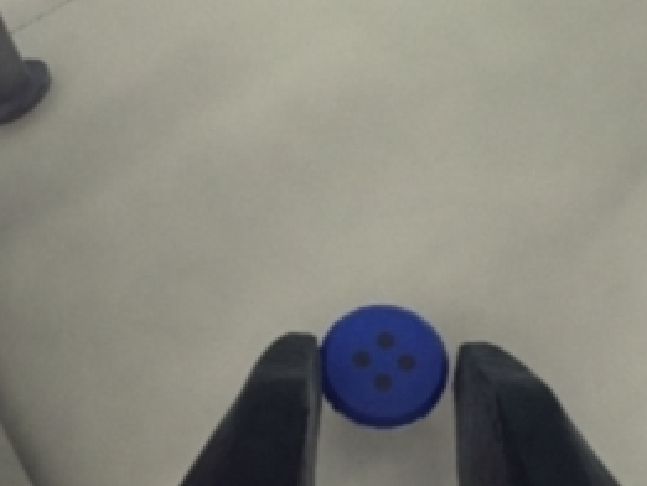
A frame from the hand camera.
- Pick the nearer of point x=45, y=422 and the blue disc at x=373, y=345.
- the blue disc at x=373, y=345
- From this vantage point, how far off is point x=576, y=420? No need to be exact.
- 5 inches
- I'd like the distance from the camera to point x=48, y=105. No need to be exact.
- 8 inches
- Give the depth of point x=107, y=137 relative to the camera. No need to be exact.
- 8 inches
